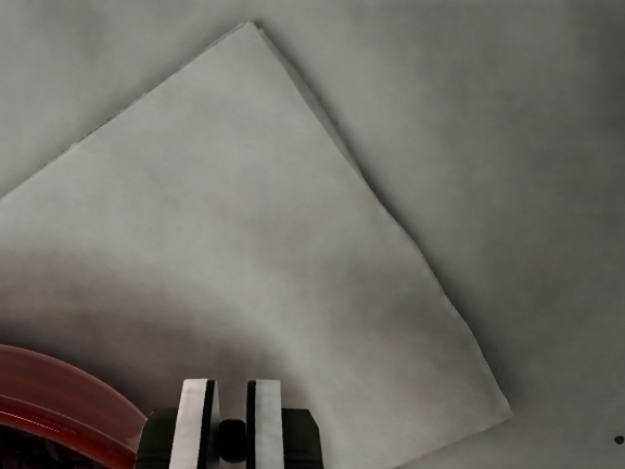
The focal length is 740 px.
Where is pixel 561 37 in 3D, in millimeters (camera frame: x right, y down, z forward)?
(61, -48, 186)

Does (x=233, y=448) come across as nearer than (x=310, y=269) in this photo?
Yes

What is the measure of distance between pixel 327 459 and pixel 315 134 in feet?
0.366

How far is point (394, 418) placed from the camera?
0.233 meters

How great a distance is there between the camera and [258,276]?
8.21 inches

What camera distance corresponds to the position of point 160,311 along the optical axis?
21.2 centimetres

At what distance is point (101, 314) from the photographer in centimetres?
21.2

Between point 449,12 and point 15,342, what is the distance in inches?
5.99

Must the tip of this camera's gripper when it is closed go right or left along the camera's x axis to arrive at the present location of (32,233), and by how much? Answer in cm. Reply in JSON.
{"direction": "left", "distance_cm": 6.0}

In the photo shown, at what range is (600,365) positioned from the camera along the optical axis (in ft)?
0.774

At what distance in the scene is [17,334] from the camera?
0.214m

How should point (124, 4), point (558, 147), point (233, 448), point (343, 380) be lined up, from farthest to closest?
point (343, 380) > point (558, 147) > point (124, 4) > point (233, 448)

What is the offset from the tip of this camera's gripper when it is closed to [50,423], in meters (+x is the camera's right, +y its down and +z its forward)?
(-0.041, 0.003, 0.006)

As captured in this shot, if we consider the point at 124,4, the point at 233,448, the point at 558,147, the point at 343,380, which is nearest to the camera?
the point at 233,448

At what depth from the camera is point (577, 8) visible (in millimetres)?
182

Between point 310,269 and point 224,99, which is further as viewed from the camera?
point 310,269

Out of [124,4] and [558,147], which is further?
[558,147]

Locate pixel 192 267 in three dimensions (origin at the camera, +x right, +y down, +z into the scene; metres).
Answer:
(-0.034, 0.009, 0.206)

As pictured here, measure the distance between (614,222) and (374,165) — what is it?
0.070 m

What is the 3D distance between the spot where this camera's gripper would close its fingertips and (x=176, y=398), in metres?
0.080

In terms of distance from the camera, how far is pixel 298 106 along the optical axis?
185 millimetres

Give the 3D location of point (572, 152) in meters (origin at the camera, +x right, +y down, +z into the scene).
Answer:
(0.069, -0.022, 0.201)

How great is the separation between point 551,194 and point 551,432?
0.088 metres

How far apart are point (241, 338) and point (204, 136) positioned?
6.4 centimetres

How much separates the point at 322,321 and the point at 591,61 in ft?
0.327

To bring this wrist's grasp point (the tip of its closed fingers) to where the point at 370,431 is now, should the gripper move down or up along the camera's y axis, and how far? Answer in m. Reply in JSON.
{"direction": "down", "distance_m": 0.024}

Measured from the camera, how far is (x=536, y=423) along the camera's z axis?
0.246 metres
